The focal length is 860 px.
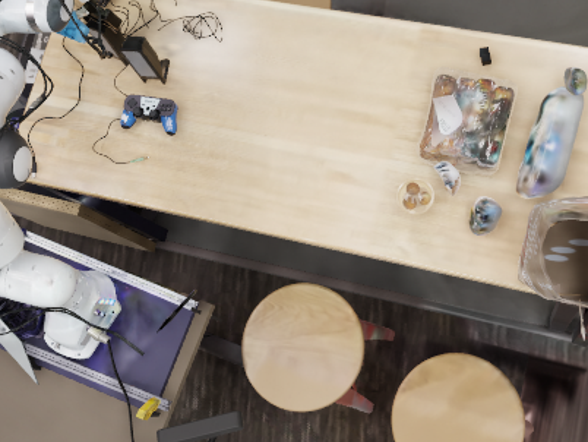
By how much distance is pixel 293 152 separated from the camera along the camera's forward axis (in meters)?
2.10

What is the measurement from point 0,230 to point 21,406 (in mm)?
706

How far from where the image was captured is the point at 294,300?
2.34 metres

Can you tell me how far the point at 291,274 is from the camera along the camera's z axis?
304.1 cm

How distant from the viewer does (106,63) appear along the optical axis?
2.28 metres

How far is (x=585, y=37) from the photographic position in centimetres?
298.2

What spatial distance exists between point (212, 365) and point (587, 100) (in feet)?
5.41

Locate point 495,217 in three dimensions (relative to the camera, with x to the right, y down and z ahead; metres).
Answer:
(0.444, -0.008, 1.878)

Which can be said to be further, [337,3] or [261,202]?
[337,3]

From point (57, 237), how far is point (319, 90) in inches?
61.44

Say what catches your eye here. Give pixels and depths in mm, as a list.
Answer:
- packaged food (476, 117): 1914 mm
- paper bag (546, 251): 1905 mm
- stool (476, 422): 2180 mm
- elongated wrapped package (559, 129): 1877 mm

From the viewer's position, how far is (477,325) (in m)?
2.85

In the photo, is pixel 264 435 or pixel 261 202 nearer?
pixel 261 202

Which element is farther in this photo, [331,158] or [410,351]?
[410,351]

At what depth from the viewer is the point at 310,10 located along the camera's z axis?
217.2cm

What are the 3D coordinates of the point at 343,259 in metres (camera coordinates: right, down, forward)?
(0.172, 0.135, 3.013)

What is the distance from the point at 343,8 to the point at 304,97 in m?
1.22

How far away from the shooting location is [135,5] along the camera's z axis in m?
2.21
